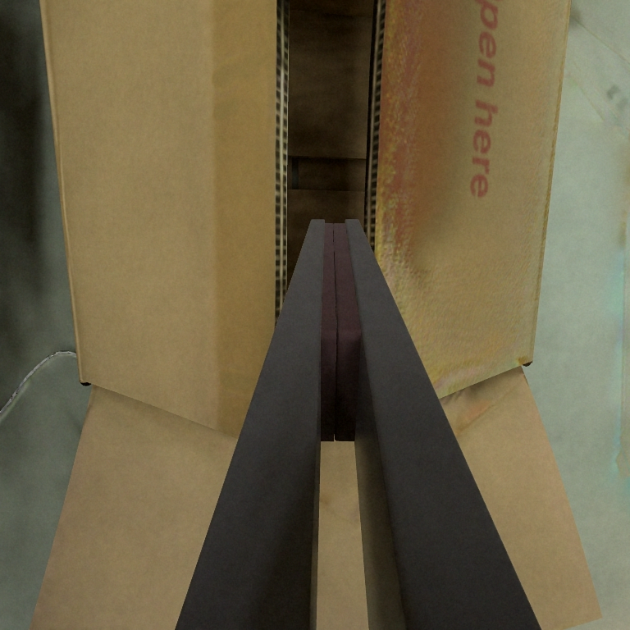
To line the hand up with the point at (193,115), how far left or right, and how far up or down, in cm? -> Left 5.7 cm, up 3.3 cm.
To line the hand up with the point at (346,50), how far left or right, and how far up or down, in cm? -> Right 1.6 cm, up 9.2 cm.
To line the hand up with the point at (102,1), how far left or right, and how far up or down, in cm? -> Left 10.5 cm, up 7.8 cm.
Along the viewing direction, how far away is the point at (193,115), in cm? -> 15.1 cm.
